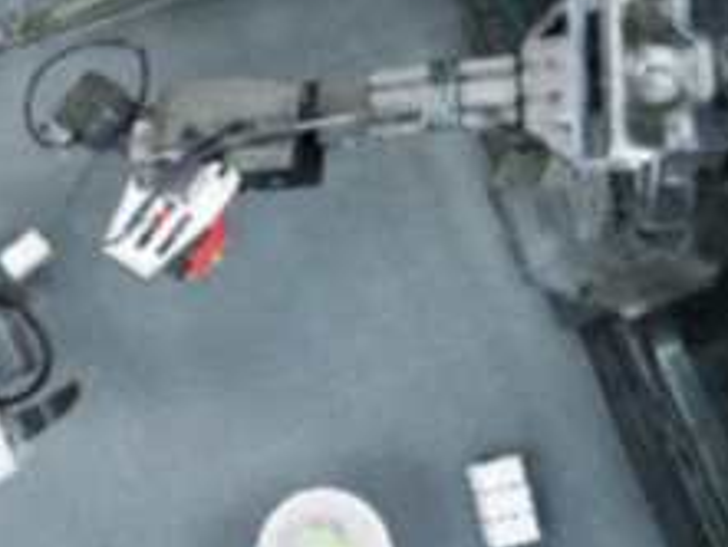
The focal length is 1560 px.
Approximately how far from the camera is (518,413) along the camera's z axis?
1.32 metres

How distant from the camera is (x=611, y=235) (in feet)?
4.06

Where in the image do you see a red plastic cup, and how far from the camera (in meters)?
(317,505), 1.238 meters

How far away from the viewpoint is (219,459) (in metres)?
1.28

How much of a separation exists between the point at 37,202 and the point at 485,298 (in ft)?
1.26

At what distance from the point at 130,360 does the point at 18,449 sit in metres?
0.20

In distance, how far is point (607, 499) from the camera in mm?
1317

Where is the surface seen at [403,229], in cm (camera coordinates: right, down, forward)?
(3.3, -3.8, 132.3)

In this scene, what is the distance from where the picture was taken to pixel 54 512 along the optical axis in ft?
4.14

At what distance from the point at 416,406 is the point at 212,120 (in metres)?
0.40

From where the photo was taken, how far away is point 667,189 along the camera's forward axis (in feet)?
3.74

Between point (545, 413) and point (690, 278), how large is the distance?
0.17 m

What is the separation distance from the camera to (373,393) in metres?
1.30

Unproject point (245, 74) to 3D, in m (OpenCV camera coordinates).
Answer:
(-0.101, -0.170, 1.322)

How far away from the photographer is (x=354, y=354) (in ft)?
4.28
